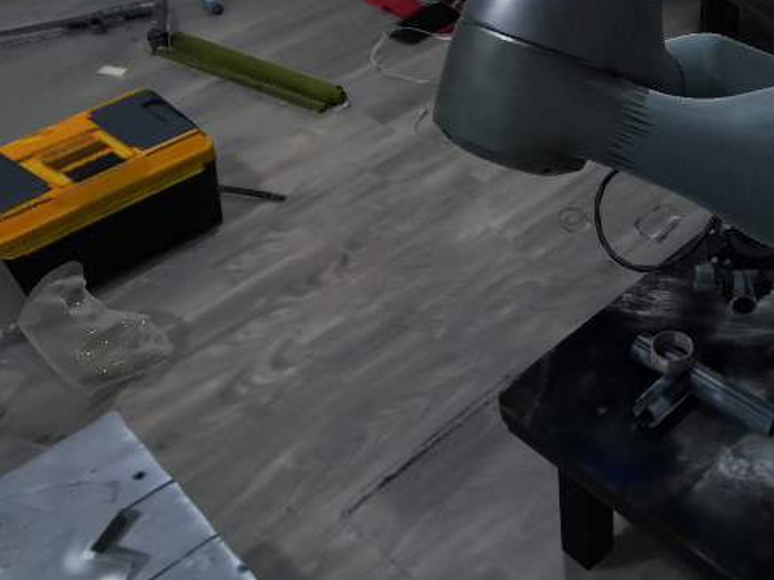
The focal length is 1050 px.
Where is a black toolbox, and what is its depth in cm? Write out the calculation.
Position in the image: (112, 199)
Opposite edges: (59, 122), (124, 275)
Apparent size = sqrt((124 - 59)^2 + (275 - 122)^2) = 166 px
Actual size ≈ 27.3 cm
Distance from the camera = focal length * actual size / apparent size = 1050 * 27.3 / 166 = 172.7 cm
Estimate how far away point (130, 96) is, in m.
1.777
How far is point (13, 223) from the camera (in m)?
1.532
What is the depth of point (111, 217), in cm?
163.5
